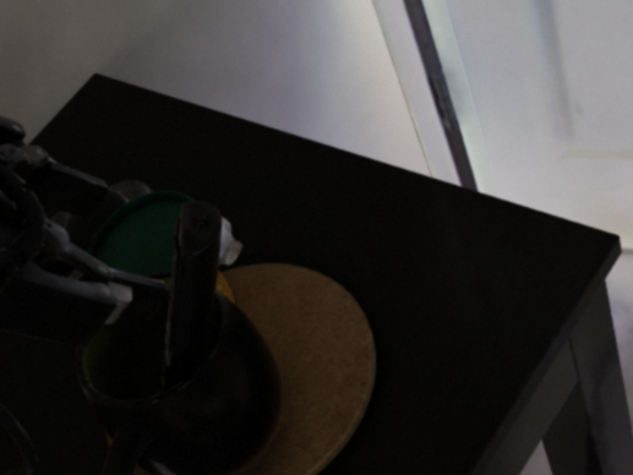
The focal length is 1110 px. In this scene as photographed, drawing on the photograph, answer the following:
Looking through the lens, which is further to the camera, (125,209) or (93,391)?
(125,209)

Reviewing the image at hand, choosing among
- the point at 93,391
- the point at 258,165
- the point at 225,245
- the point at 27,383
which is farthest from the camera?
the point at 258,165

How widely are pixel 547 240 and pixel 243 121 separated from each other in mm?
280

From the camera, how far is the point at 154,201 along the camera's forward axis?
0.733 m

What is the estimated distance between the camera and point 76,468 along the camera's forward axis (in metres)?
0.716

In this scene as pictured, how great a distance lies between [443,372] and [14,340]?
0.325 meters

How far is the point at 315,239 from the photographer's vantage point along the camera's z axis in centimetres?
77.7

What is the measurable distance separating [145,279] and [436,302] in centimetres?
24.4

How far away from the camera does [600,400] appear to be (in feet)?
2.620

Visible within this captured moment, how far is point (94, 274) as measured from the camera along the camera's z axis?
1.622 ft

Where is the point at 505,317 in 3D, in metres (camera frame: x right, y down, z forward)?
(0.117, 0.050, 0.687)

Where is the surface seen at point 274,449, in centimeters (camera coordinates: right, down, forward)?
(-2.5, 12.8, 66.6)

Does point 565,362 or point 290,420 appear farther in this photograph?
point 565,362

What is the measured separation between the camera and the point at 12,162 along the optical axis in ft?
1.710

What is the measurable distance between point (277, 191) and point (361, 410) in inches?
8.37

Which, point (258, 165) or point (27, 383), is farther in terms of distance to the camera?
point (258, 165)

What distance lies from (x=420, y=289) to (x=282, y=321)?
0.304 ft

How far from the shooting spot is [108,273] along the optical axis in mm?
500

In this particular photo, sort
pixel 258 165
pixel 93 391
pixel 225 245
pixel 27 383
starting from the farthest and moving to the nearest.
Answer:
1. pixel 258 165
2. pixel 27 383
3. pixel 225 245
4. pixel 93 391

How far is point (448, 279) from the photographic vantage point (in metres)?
0.719

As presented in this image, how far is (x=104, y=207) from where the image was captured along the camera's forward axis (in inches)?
30.76

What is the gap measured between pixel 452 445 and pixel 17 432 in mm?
311

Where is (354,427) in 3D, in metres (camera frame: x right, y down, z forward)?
(0.023, 0.114, 0.663)
